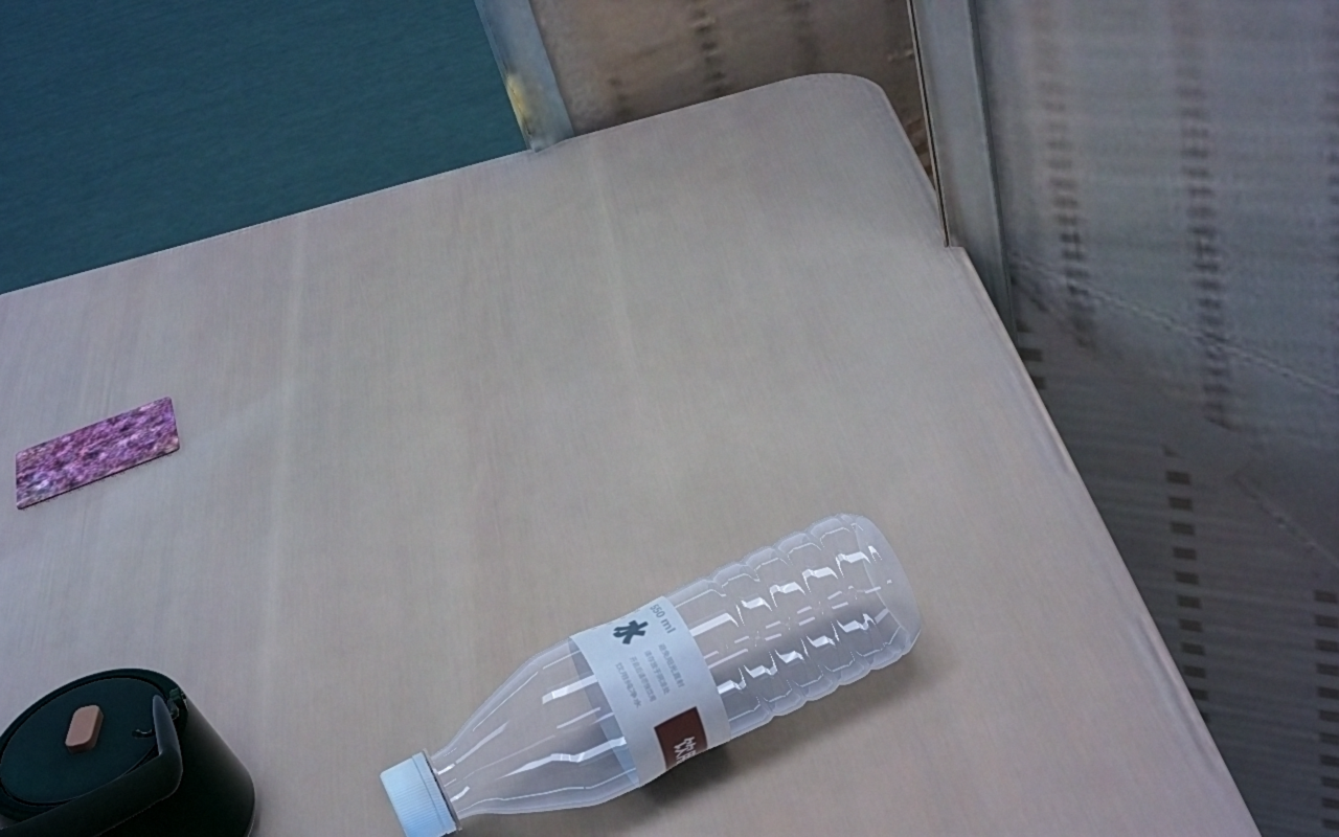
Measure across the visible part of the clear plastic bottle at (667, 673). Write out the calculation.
Real size: about 5.6 cm
Opposite edges: (636, 610), (705, 750)
Size in pixels = sqrt((705 - 636)^2 + (750 - 610)^2) = 156 px
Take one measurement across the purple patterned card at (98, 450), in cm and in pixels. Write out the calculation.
Real size: about 8.5 cm
Opposite edges: (15, 482), (175, 422)
Size in pixels = sqrt((175 - 15)^2 + (482 - 422)^2) = 171 px
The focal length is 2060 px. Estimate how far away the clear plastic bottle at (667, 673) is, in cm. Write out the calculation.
Distance from the camera = focal length * real size / size in pixels = 2060 * 5.6 / 156 = 73.9 cm
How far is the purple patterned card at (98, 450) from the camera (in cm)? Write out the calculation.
Distance from the camera = focal length * real size / size in pixels = 2060 * 8.5 / 171 = 102.4 cm
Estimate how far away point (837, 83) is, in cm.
119.1
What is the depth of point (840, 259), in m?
1.032
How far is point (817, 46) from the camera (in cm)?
127.8
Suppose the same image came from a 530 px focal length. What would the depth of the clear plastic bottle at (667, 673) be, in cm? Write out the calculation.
Distance from the camera = focal length * real size / size in pixels = 530 * 5.6 / 156 = 19.0 cm
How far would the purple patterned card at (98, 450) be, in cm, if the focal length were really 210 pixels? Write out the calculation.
Distance from the camera = focal length * real size / size in pixels = 210 * 8.5 / 171 = 10.4 cm
